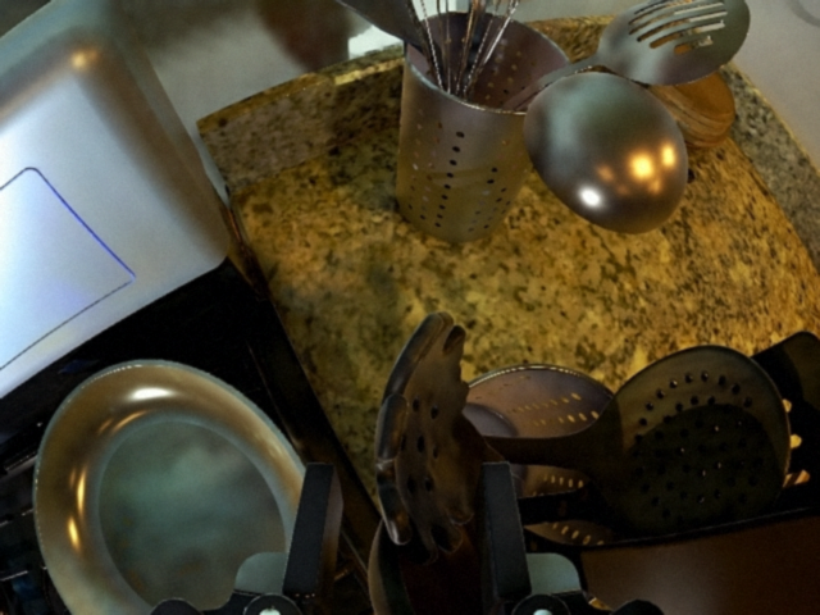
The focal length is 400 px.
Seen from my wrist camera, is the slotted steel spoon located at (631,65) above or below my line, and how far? Go 12.5 cm up.
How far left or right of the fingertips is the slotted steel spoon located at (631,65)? My estimate is 12.6 cm to the right.
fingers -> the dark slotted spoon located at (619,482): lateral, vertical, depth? Shift 9.1 cm to the right, 4.6 cm down and 2.5 cm forward.
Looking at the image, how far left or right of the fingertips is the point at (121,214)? It's 14.1 cm to the left.
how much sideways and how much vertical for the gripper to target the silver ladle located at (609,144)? Just 8.3 cm to the right and 8.1 cm up.
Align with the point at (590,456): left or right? Right, as far as I can tell.
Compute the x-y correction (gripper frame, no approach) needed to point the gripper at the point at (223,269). To line the gripper up with the point at (223,269) in its own frame, it should move 13.6 cm to the left and 1.8 cm down.
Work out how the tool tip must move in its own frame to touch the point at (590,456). Using the gripper's own axes, the move from the fingertips to the point at (590,456) is 8.2 cm to the right, 4.6 cm down and 4.1 cm forward.
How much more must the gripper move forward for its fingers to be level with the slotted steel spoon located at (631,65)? The slotted steel spoon located at (631,65): 15.6 cm.
